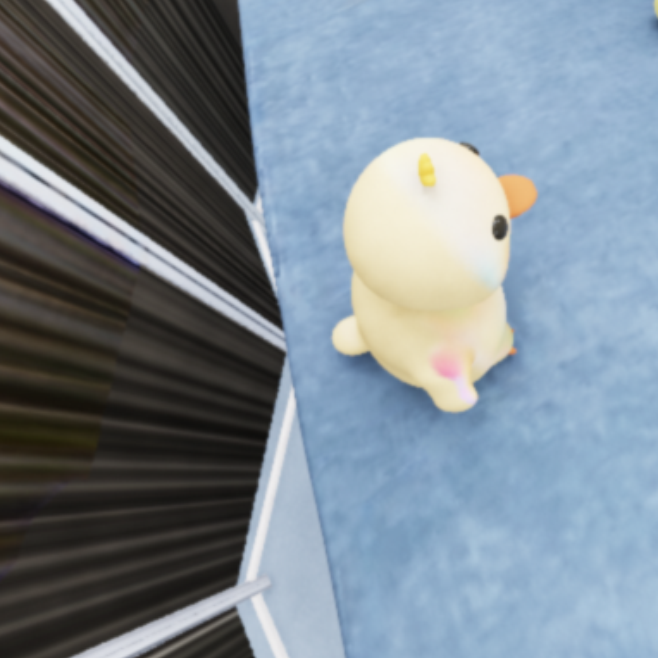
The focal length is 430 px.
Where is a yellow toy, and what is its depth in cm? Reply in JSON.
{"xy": [409, 319], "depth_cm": 25.8}
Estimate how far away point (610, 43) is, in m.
0.44
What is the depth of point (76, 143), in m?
0.58
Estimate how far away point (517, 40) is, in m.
0.47
